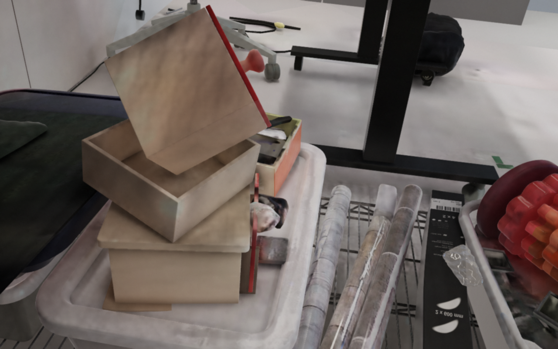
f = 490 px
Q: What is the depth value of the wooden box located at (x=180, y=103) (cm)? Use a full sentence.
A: The wooden box located at (x=180, y=103) appears at a camera distance of 47.7 centimeters.
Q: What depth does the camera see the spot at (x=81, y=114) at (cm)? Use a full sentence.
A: The image puts the spot at (x=81, y=114) at a depth of 75.5 centimeters.
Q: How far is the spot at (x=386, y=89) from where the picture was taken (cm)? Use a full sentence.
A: The range from the camera to the spot at (x=386, y=89) is 117.2 centimeters.
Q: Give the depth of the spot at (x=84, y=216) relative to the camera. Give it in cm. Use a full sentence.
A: Relative to the camera, the spot at (x=84, y=216) sits at a depth of 54.0 centimeters.
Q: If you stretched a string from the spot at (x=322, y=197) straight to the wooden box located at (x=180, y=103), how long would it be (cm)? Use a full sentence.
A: The distance separating the spot at (x=322, y=197) and the wooden box located at (x=180, y=103) is roughly 60.5 centimeters.
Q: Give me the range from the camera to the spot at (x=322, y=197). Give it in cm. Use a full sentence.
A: Looking through the camera, the spot at (x=322, y=197) is about 104.0 centimeters away.
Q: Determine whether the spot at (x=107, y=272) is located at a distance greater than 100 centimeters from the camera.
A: No.
